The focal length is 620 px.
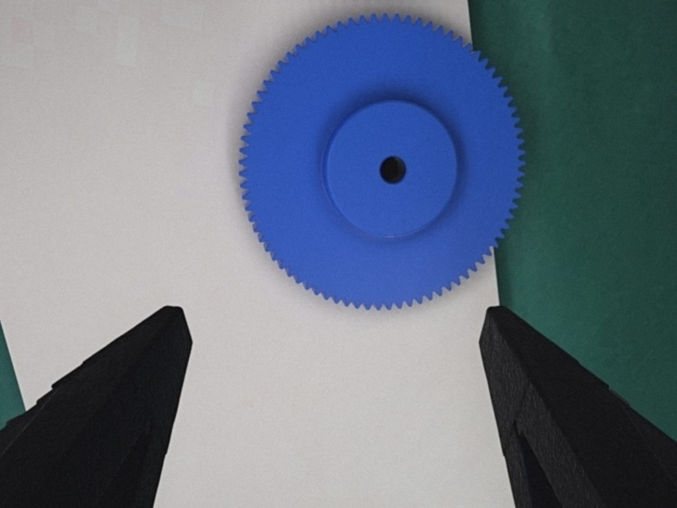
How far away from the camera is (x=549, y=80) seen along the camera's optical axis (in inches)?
11.47

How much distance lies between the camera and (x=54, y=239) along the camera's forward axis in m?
0.25

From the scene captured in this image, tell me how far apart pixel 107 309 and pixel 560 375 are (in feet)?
0.69

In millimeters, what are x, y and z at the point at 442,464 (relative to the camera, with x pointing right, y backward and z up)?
(51, -302, -103)

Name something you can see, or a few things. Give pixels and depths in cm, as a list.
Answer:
- small blue gear (350, 120): 23.8 cm

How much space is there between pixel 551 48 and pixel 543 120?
3.3 centimetres

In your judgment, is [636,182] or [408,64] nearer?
[408,64]

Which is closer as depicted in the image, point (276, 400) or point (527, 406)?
point (527, 406)

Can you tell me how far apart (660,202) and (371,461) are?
193 millimetres

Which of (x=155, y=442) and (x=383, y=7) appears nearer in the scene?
(x=155, y=442)

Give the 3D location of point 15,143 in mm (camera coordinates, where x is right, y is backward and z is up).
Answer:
(-127, -244, 44)

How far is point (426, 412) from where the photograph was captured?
29.5 centimetres

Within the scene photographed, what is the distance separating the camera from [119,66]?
245mm

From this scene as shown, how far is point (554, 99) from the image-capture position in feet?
0.96

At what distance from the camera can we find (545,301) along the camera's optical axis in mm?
312

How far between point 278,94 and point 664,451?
194mm

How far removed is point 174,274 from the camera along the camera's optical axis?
0.26m

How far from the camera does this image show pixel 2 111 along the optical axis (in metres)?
0.24
